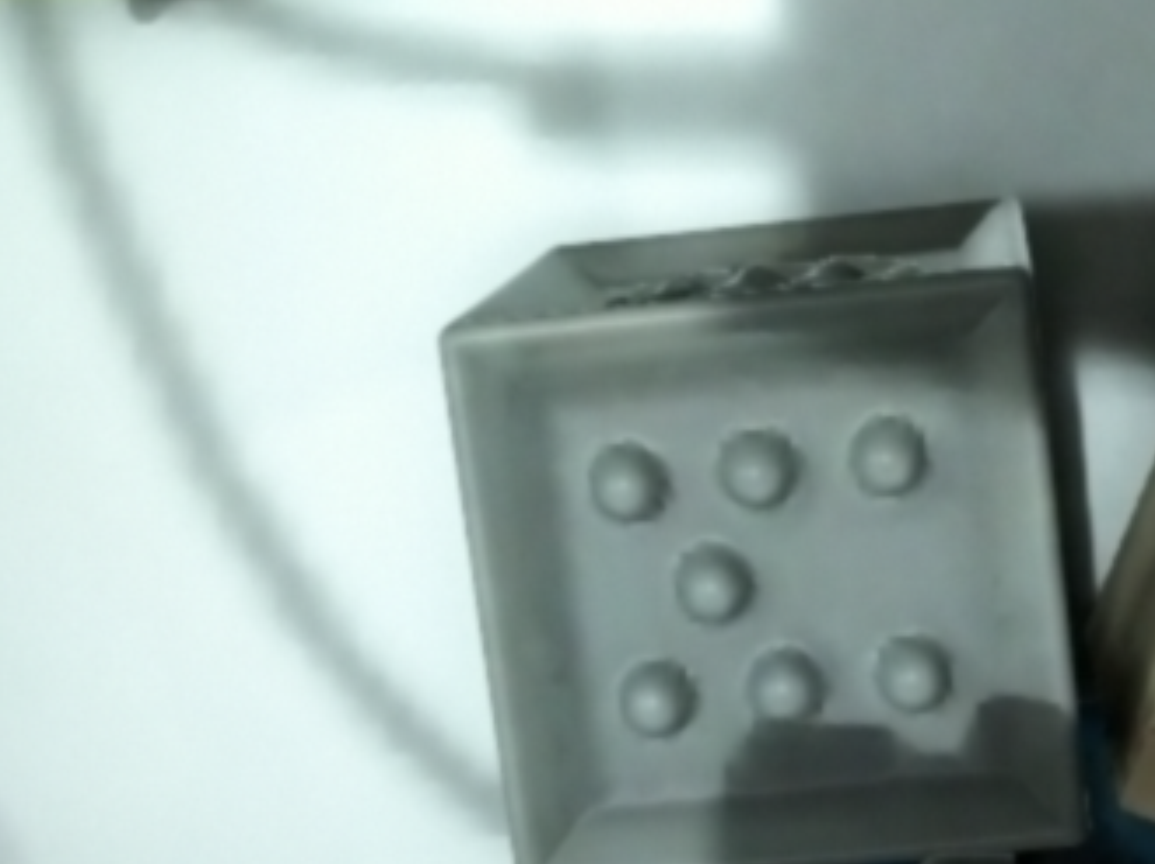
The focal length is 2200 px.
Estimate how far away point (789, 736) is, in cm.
20.7
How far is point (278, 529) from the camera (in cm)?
25.7
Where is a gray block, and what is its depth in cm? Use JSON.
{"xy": [845, 554], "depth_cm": 20.4}
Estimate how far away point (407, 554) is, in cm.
25.7
